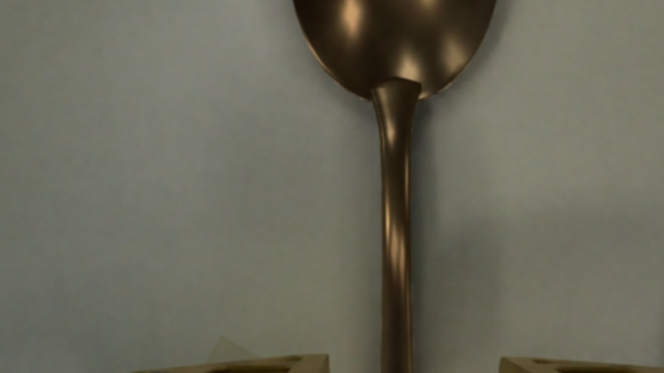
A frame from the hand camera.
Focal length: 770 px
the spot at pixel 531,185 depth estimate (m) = 0.168
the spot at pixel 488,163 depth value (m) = 0.168
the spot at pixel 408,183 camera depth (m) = 0.158
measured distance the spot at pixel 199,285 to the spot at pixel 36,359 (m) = 0.040
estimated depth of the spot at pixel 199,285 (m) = 0.173
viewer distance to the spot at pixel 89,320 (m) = 0.175
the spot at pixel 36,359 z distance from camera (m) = 0.176
